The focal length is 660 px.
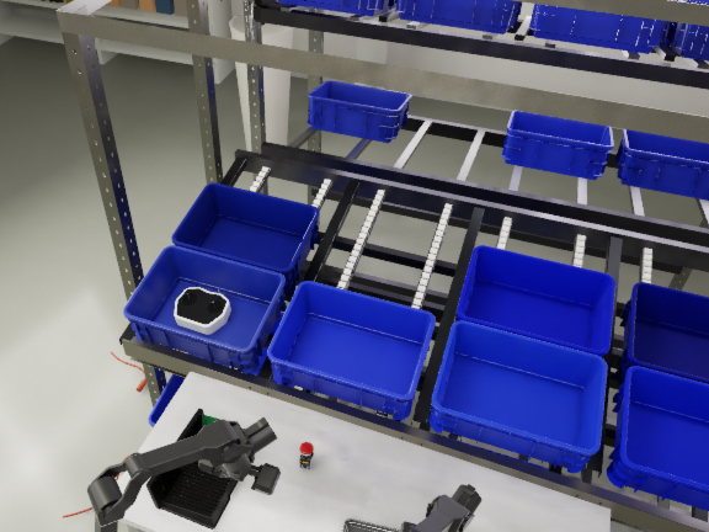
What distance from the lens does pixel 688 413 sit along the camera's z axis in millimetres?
1871

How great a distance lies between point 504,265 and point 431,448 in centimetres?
63.3

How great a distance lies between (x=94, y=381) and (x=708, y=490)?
2.466m

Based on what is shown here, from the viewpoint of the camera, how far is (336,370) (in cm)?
197.6

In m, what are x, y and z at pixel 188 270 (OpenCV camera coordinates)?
(-0.543, 0.014, 2.133)

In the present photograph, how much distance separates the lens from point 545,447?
5.669 ft

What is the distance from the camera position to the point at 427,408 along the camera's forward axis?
1890 mm

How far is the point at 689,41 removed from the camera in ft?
7.104

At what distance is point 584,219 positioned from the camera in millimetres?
2569

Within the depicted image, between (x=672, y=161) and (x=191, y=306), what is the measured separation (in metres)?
1.942

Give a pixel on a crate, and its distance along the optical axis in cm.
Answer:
[665,447], 183.7 cm

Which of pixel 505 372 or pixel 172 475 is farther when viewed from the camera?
pixel 505 372

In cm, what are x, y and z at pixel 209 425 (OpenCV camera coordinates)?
(-30.3, 33.4, 136.3)

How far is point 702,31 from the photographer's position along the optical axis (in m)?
2.144

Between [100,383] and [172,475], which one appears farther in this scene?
[100,383]

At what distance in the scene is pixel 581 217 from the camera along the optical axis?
101.00 inches

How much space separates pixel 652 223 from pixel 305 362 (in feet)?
4.644

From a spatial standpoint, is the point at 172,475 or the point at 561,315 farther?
the point at 561,315
